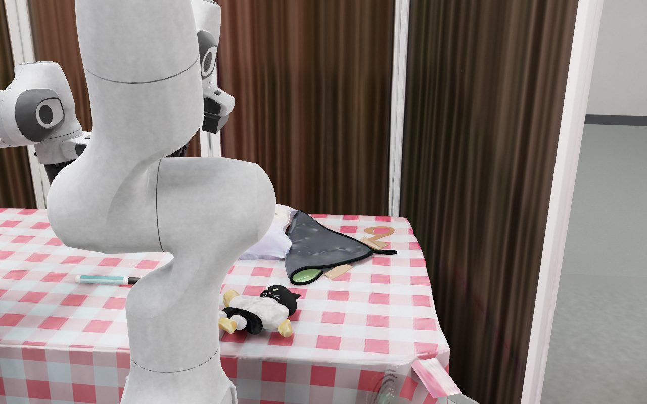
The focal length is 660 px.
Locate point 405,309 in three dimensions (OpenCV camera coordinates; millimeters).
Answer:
(154, 201, 1242)

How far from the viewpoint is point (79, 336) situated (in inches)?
44.89

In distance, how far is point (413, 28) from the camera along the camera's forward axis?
1762 mm

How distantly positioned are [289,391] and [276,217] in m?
0.481

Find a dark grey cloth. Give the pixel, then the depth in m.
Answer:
(335,251), 1.440 m

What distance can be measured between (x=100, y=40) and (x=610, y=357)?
2.173 meters

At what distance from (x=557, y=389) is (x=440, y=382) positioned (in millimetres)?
1172

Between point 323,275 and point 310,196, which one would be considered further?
point 310,196

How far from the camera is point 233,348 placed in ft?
3.654

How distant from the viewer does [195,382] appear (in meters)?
0.801

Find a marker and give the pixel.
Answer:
(123, 279)

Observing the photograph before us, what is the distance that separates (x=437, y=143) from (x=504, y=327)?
0.528 metres

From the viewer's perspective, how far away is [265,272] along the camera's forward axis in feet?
4.496

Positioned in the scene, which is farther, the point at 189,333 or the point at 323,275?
the point at 323,275

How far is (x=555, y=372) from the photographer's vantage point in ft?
7.178

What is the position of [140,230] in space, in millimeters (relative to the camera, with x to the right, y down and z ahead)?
(-199, 30, 720)

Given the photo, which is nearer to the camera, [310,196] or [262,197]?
[262,197]

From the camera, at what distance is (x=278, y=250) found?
1.426 m

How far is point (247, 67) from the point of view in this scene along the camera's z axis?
70.83 inches
